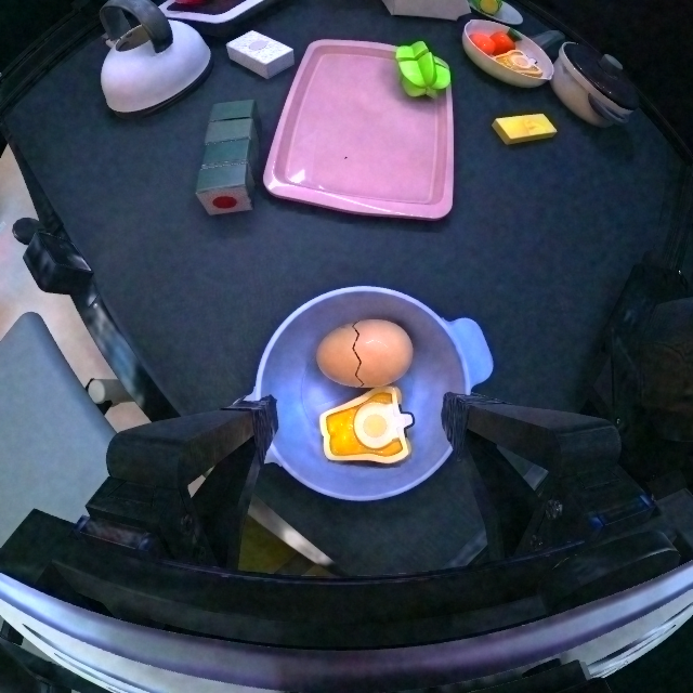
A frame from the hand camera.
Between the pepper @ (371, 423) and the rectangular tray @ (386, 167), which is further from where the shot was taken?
The rectangular tray.

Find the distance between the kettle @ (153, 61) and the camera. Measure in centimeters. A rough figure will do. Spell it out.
Twenty centimetres.

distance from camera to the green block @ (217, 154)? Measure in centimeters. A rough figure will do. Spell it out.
Twenty-one centimetres.

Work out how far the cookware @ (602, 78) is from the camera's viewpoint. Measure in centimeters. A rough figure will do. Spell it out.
Twenty-one centimetres.

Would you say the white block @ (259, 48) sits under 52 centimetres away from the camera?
Yes.

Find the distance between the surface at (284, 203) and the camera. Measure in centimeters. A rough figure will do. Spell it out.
Twenty-five centimetres.

